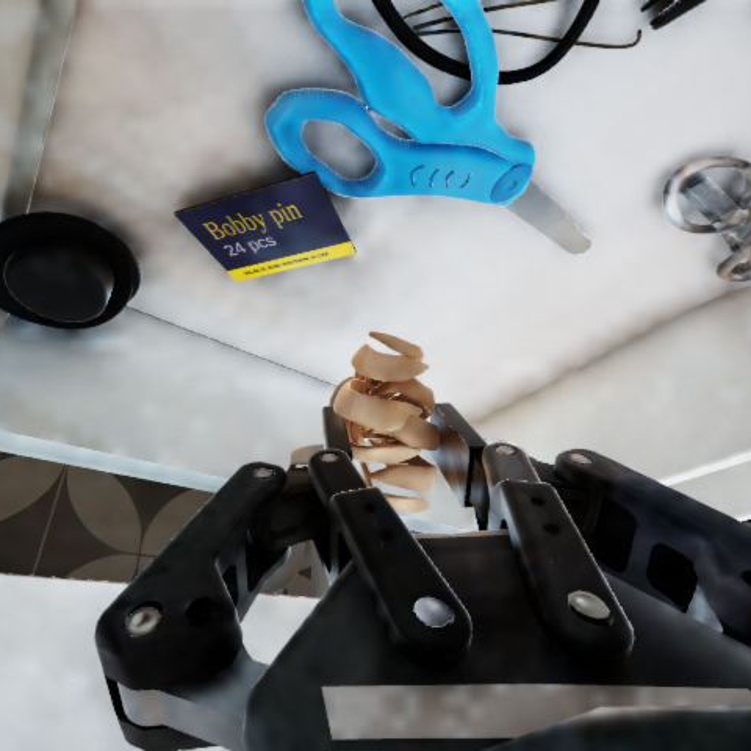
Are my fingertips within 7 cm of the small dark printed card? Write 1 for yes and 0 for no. 0
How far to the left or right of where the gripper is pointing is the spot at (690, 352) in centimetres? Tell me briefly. 14.7 cm right, more or less.
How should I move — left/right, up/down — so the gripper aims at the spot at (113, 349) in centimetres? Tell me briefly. About 10.6 cm left and 2.5 cm up.
